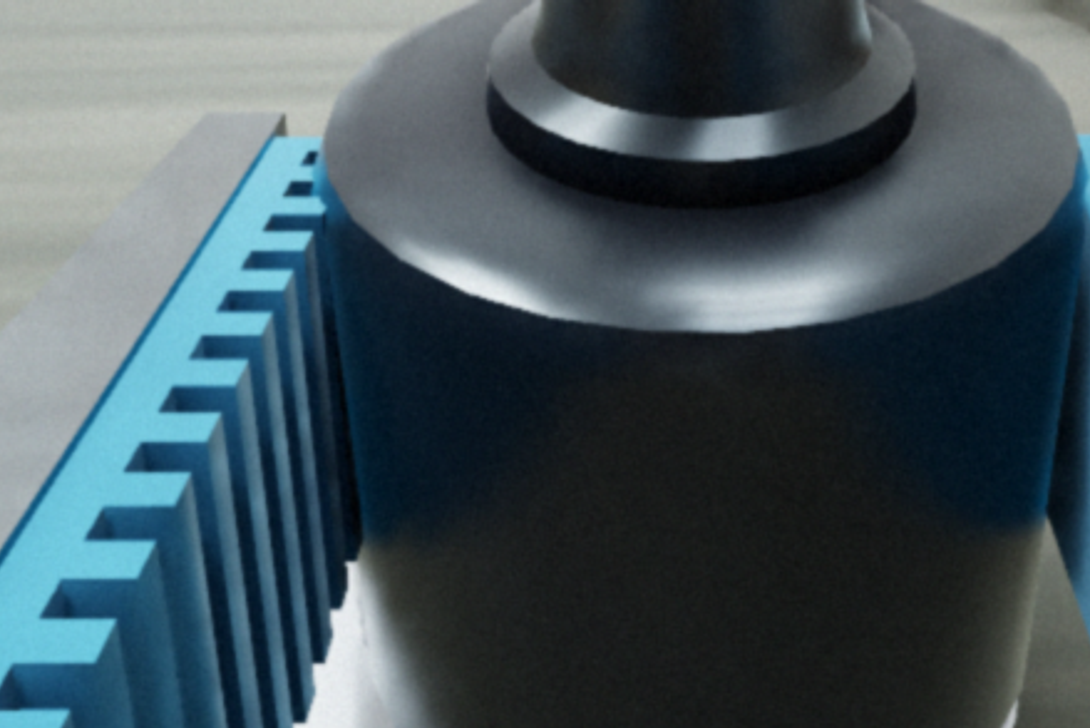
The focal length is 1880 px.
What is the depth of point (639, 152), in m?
0.071
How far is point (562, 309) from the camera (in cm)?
6.8
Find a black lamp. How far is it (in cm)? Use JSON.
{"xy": [679, 503], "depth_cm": 7.1}
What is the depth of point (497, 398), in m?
0.070
